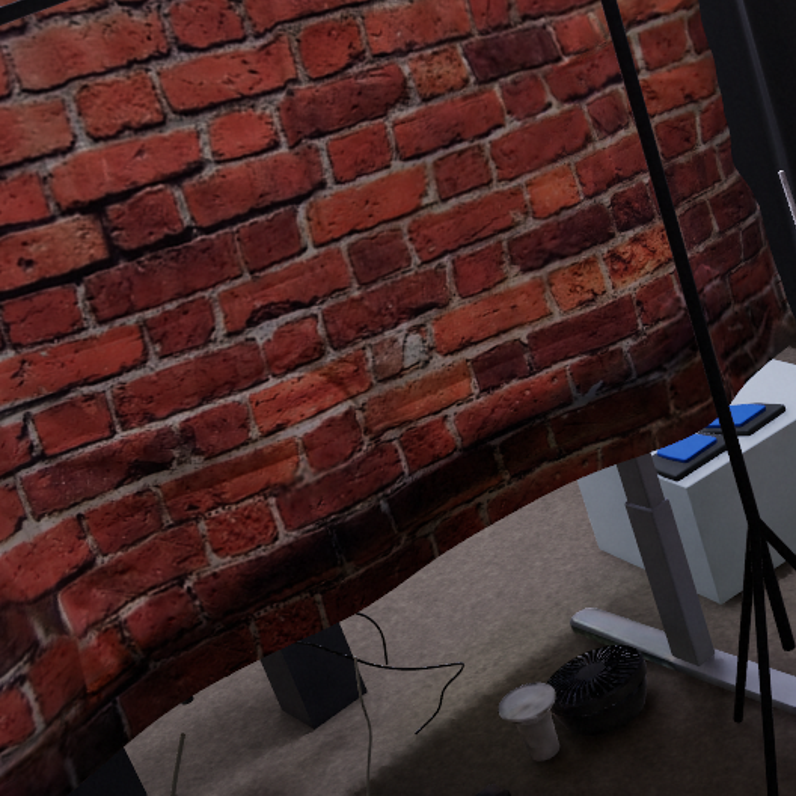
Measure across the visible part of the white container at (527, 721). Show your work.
Physical size ≈ 13.4 cm
Opposite edges: (525, 684), (530, 756)
Size in the image = √((530 - 525)² + (756 - 684)²) = 72 px
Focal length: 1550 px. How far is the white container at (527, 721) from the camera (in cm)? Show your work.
Distance = focal length × physical size / size in the image = 1550 × 13.4 / 72 = 288.5 cm
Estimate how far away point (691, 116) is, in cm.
242.2
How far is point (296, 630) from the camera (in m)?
2.030
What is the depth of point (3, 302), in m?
1.785
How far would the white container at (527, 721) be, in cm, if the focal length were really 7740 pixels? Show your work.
Distance = focal length × physical size / size in the image = 7740 × 13.4 / 72 = 1440.5 cm
